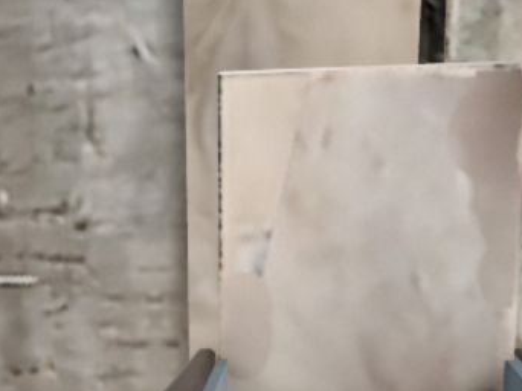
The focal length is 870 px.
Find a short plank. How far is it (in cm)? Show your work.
Pixel: (402, 255)
Endpoints: (218, 248), (520, 248)
Span in the image = 520 − 218 = 302 px
Physical span ≈ 5.8 cm
Depth = focal length × physical span / span in the image = 870 × 5.8 / 302 = 16.7 cm
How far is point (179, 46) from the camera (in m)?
0.252
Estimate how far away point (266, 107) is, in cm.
16.4
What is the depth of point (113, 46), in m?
0.252
